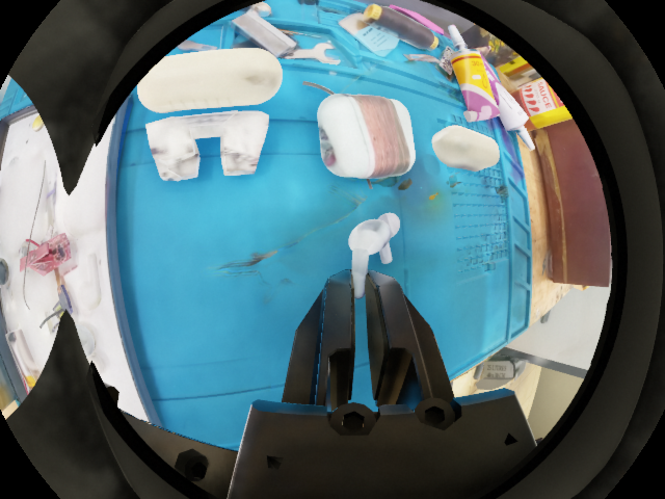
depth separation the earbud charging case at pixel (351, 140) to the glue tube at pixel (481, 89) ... 5 centimetres
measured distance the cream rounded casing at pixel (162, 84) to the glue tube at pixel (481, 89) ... 21 centimetres
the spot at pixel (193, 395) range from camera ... 10 centimetres
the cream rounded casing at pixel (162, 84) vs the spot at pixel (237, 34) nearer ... The cream rounded casing at pixel (162, 84)
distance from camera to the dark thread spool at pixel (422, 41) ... 14 centimetres
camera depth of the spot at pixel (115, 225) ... 9 centimetres
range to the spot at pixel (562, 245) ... 21 centimetres
